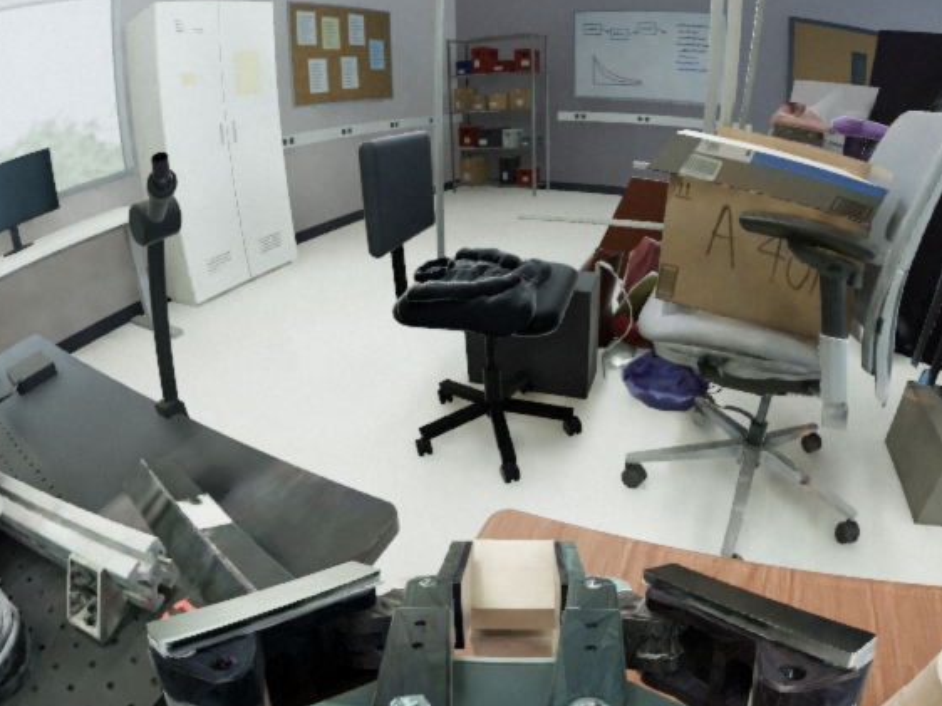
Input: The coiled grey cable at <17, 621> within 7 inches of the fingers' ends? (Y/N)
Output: N
